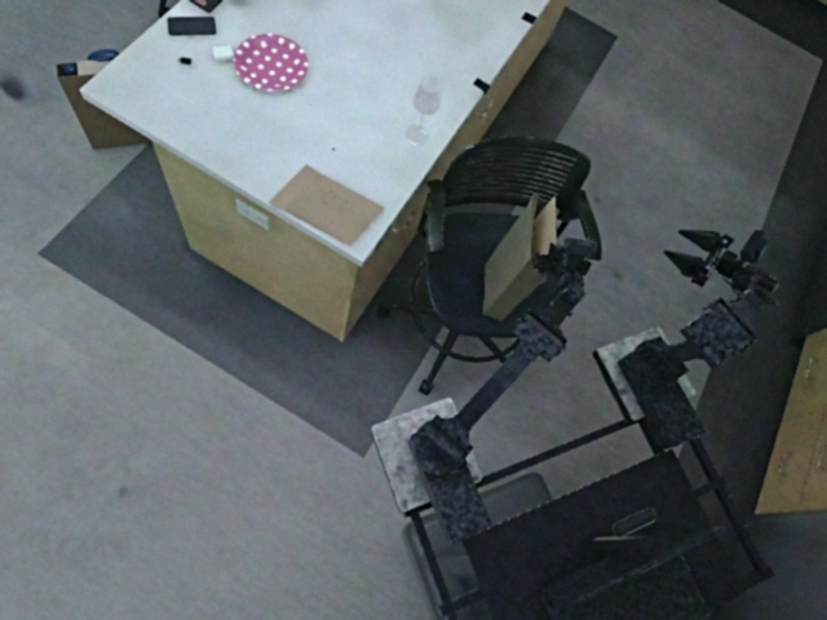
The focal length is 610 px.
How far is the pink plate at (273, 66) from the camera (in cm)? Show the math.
Physical size: about 22.0 cm
Opposite edges: (234, 62), (307, 62)
Size in the image = 307 - 234 = 73 px
Distance = focal length * physical size / size in the image = 610 * 22.0 / 73 = 183.8 cm
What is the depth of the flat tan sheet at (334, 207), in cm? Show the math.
Physical size: about 20.4 cm
Opposite edges: (306, 191), (367, 227)
Size in the image = sqrt((367 - 306)^2 + (227 - 191)^2) = 71 px
Distance = focal length * physical size / size in the image = 610 * 20.4 / 71 = 175.3 cm
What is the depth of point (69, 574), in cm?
208.2
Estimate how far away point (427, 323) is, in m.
2.652
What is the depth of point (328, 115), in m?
1.856
